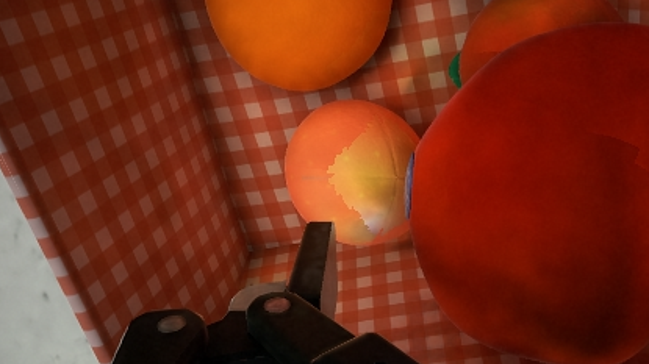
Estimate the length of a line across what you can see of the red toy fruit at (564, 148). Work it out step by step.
Real size ≈ 7.5 cm
Opposite edges: (523, 357), (589, 23)
Size in the image = √((589 − 523)² + (357 − 23)²) = 340 px
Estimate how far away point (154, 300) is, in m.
0.18
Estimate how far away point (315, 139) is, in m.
0.18
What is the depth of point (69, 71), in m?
0.16
